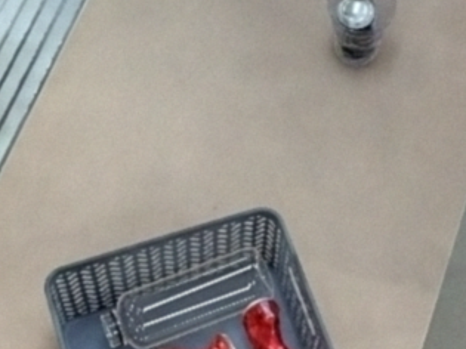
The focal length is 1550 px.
- How far back from the lens is the clear plastic bottle at pixel (225, 290) in metres? Use a full sentence.
- The distance from the camera to the clear plastic bottle at pixel (225, 290) is 1.92 metres.
- Can I get the width of the clear plastic bottle at pixel (225, 290) in metres? Use a full sentence.
- Side to side, the width of the clear plastic bottle at pixel (225, 290) is about 0.07 metres.
- Along whichever side is longest, how long is the clear plastic bottle at pixel (225, 290) in metres? Use a full sentence.
- In the real world, the longest dimension of the clear plastic bottle at pixel (225, 290) is about 0.22 metres.
